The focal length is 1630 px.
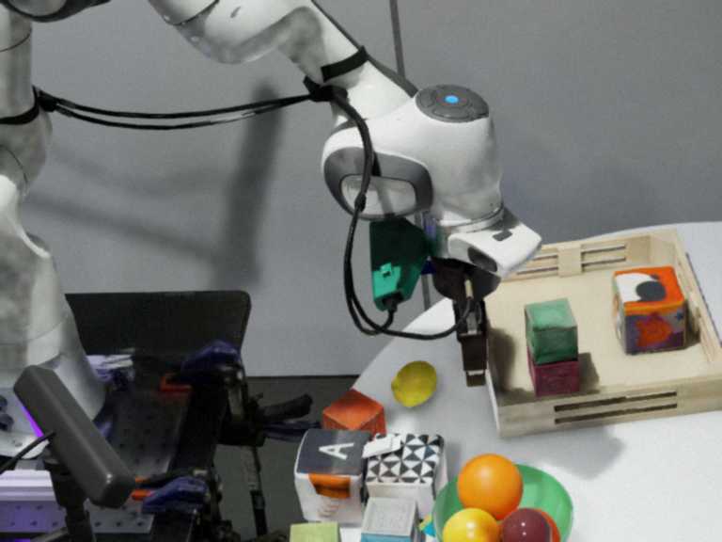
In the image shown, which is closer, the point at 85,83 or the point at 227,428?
the point at 227,428

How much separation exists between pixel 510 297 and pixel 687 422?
1.043ft

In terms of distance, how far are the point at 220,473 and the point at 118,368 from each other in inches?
39.63

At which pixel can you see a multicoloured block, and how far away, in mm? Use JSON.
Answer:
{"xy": [634, 308], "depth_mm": 1995}

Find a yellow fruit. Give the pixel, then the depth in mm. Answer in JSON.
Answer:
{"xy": [405, 388], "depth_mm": 1984}

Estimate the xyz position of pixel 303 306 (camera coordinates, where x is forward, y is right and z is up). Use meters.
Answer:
(3.069, -0.109, -0.066)

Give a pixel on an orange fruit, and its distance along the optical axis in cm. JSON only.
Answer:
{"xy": [503, 492], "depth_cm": 174.6}

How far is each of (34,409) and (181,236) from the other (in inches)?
65.61

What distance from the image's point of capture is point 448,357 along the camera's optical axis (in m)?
2.085

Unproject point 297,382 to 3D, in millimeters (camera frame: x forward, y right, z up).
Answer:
(3183, -124, -217)

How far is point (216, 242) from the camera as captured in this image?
9.824ft

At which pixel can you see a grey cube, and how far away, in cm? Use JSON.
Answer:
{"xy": [380, 521], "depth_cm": 180.4}

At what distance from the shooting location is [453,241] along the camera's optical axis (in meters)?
1.687

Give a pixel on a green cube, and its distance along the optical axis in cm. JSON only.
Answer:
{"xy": [557, 317], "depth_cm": 195.2}

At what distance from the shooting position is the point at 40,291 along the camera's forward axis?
1.818 metres

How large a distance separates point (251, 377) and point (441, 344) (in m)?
1.146

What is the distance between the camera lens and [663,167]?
110.01 inches

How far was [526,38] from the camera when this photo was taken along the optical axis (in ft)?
8.738

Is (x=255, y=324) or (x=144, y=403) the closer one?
(x=144, y=403)

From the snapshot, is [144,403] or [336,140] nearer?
[336,140]

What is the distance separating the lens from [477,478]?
174.9 centimetres

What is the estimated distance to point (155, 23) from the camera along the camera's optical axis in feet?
8.916
